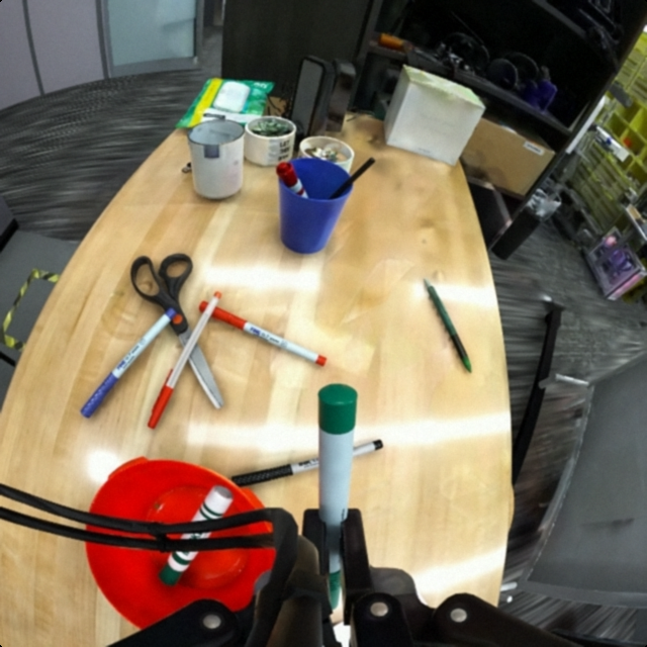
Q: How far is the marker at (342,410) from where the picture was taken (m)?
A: 0.069 m.
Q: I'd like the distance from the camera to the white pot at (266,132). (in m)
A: 0.425 m.
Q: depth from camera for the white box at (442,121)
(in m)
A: 0.491 m.
